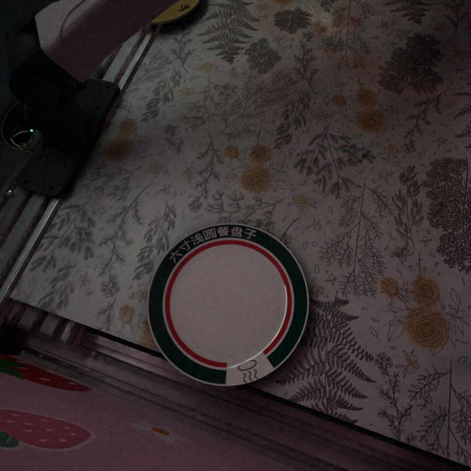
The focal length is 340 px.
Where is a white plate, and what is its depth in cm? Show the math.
Location: (233, 308)
Opposite edges: (228, 223), (228, 386)
Size in the image = 386 - 223 = 163 px
True size ≈ 18.1 cm
Distance = focal length · true size / size in the image = 340 · 18.1 / 163 = 37.8 cm
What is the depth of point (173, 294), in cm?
40.0
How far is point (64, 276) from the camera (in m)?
0.425
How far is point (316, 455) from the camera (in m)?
0.378
